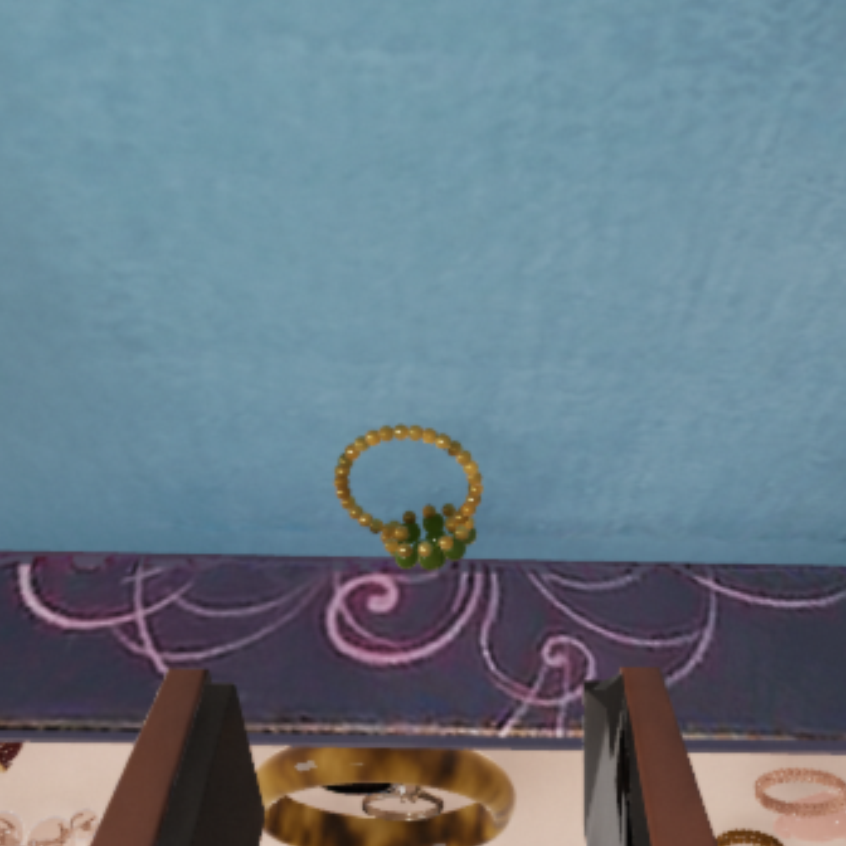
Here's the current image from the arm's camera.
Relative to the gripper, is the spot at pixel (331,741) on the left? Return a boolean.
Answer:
True
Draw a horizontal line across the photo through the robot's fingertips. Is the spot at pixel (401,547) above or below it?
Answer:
The spot at pixel (401,547) appears above the robot's fingertips in the photo.
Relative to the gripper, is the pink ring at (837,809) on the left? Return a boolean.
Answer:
False
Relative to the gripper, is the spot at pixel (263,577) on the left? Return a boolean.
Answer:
True
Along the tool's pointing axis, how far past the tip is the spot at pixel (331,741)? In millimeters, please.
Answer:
About 16 mm.
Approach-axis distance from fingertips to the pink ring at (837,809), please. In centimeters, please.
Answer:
The pink ring at (837,809): 5.9 cm.
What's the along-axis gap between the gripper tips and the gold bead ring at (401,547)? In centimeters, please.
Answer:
3.4 cm from the fingertips.
